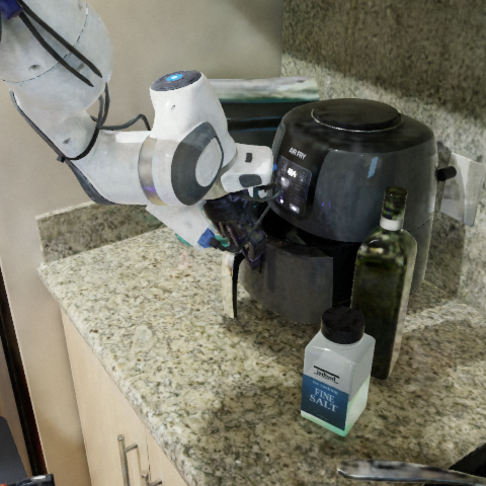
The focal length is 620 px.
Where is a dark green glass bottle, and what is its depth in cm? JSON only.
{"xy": [377, 256], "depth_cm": 85.6}
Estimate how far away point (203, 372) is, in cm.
97.3
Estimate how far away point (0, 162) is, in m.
1.117
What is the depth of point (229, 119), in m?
1.189
